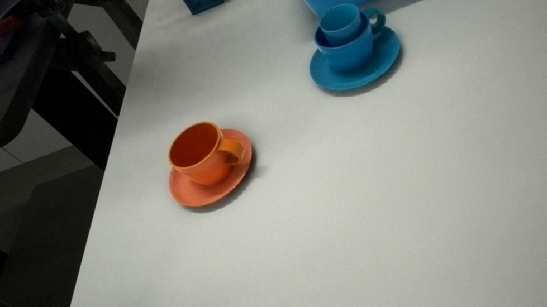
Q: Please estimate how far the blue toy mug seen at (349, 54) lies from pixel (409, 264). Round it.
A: about 22cm
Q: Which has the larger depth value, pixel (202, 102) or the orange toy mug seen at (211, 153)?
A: pixel (202, 102)
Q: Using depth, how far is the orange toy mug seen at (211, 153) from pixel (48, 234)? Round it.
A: about 105cm
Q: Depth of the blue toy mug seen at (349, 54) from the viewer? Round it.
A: about 47cm
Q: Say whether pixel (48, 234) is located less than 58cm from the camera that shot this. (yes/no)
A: no
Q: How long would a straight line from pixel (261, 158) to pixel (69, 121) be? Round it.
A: about 54cm
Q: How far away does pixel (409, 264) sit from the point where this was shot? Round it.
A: about 35cm
